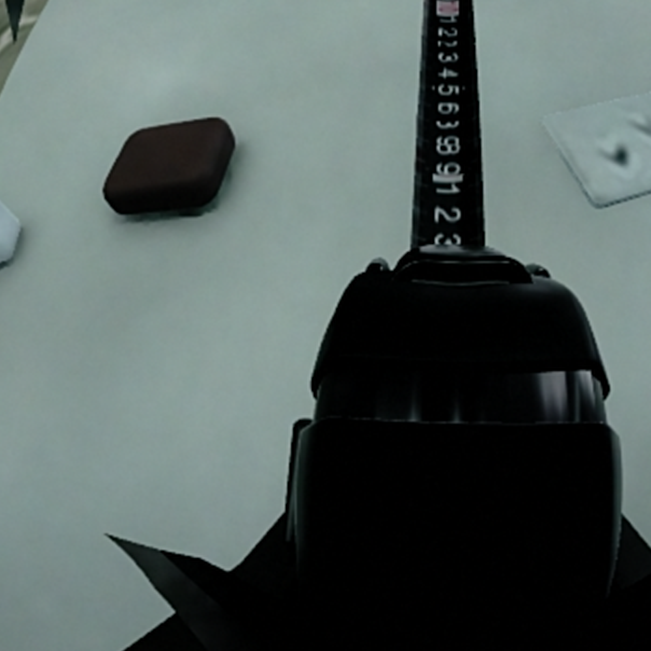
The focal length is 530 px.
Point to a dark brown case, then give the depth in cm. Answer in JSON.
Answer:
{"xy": [168, 150], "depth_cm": 28.8}

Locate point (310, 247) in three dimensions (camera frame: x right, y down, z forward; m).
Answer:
(-0.008, -0.039, 0.262)

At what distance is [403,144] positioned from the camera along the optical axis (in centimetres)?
27.8

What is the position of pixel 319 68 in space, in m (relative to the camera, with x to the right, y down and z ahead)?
(-0.008, -0.173, 0.328)

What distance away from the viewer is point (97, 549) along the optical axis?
0.22 metres

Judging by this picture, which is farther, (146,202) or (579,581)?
(146,202)

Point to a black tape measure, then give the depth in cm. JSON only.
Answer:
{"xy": [495, 523], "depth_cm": 5.3}

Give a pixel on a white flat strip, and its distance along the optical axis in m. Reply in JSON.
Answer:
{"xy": [637, 142], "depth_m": 0.240}

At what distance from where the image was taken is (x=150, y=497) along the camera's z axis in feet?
0.74

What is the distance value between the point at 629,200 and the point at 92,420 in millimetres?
294

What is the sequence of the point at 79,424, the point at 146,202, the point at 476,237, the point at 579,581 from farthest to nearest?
the point at 146,202, the point at 79,424, the point at 476,237, the point at 579,581

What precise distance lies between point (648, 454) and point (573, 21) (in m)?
0.30

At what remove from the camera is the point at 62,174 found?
0.34 m

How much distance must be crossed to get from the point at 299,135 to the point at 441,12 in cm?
12.6

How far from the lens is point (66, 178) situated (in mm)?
342

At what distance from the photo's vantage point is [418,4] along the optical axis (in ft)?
1.12

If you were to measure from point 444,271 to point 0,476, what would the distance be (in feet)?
0.92

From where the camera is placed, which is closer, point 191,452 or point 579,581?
point 579,581

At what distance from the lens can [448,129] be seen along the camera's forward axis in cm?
16.8

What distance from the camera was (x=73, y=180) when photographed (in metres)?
0.34
